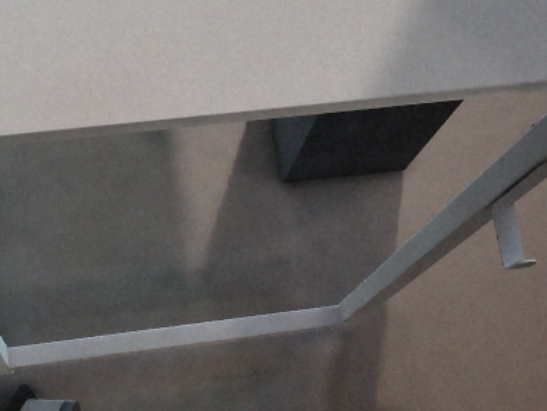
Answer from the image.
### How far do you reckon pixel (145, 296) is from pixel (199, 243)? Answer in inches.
3 in.

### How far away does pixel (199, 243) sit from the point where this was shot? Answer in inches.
47 in.

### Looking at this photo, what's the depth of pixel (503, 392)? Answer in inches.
47 in.

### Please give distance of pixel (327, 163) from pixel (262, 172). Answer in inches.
3 in.

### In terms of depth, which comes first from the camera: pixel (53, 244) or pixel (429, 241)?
Pixel (429, 241).

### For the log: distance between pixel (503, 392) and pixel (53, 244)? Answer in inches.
20 in.

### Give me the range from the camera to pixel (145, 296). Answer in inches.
46 in.

